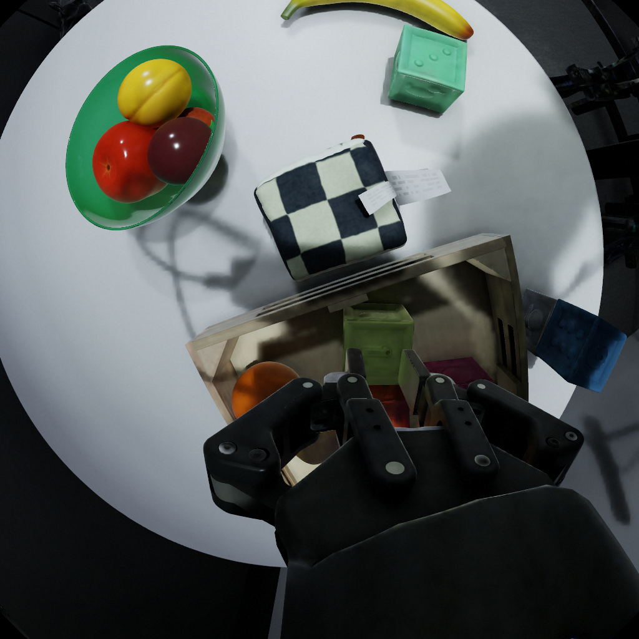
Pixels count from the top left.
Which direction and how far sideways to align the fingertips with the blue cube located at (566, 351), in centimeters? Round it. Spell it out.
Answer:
right sixteen centimetres
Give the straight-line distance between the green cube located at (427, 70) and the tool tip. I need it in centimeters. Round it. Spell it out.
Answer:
twenty-two centimetres
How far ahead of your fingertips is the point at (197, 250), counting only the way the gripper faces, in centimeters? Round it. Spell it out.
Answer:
eleven centimetres
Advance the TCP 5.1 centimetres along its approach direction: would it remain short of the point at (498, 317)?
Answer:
yes
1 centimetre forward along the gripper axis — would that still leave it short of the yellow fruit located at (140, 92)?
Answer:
yes
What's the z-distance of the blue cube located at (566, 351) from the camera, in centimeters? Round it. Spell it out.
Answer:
eighteen centimetres
